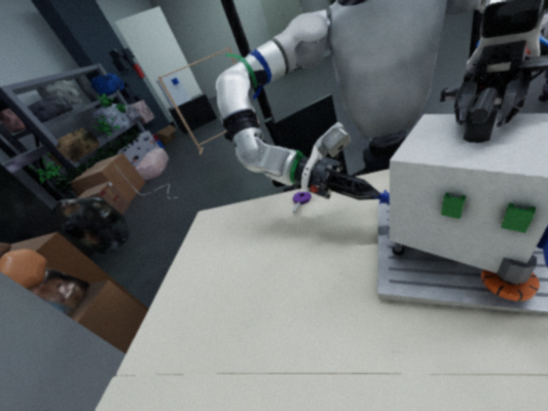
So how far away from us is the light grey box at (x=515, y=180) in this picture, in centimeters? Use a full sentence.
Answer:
The camera sees the light grey box at (x=515, y=180) at a depth of 19.9 cm.
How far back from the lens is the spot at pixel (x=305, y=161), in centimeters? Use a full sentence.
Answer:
The distance between the lens and the spot at pixel (x=305, y=161) is 40.6 cm.
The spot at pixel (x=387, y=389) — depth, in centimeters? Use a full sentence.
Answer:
From the lens, the spot at pixel (x=387, y=389) is about 24.9 cm away.
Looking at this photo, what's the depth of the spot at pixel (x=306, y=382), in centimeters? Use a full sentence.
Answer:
From the lens, the spot at pixel (x=306, y=382) is about 28.0 cm away.
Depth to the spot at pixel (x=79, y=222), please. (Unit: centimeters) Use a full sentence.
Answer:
Looking through the camera, the spot at pixel (x=79, y=222) is about 159.9 cm away.
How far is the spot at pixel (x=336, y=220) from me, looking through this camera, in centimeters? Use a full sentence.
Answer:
From where the picture was taken, the spot at pixel (x=336, y=220) is about 46.8 cm away.
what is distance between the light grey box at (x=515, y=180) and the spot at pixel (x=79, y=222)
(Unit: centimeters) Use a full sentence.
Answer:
A string stretched from the light grey box at (x=515, y=180) to the spot at pixel (x=79, y=222) would measure 201.0 cm.
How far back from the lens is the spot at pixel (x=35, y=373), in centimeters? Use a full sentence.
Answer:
The distance between the lens and the spot at pixel (x=35, y=373) is 51.3 cm.
